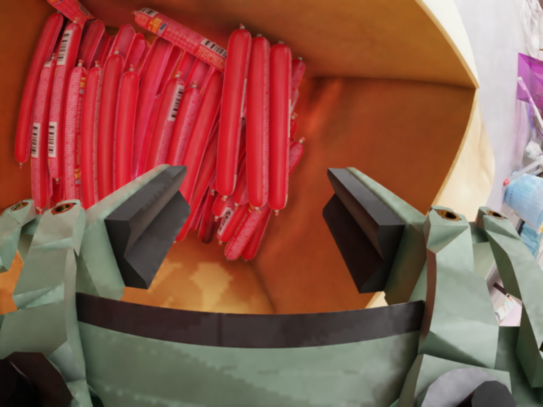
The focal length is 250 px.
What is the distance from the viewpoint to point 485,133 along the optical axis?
110 mm

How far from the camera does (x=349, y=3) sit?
0.271ft

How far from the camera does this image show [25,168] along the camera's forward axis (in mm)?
166

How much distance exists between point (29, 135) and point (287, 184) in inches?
9.68

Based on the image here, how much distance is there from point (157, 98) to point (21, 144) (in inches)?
5.53

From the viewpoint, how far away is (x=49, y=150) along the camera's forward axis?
0.148m

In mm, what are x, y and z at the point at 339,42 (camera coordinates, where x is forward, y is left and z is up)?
(128, -43, 102)

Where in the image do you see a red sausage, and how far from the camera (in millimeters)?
(253,176), 191 millimeters

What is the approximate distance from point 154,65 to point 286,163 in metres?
0.144

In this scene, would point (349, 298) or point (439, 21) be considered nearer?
point (439, 21)

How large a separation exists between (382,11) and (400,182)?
0.304 feet

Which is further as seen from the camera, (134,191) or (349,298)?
(349,298)

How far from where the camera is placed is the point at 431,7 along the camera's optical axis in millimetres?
62

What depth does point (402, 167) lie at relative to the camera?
5.09 inches

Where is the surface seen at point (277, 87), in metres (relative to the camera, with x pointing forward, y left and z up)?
(0.170, -0.005, 0.087)

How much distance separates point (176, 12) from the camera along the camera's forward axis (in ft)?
0.482

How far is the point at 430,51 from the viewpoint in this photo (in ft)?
0.284
